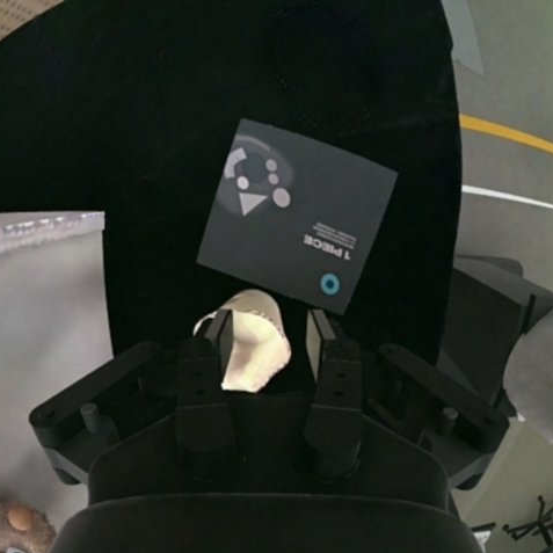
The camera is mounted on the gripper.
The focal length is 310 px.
how wide the black product box is?
A) 17 cm
B) 11 cm
B
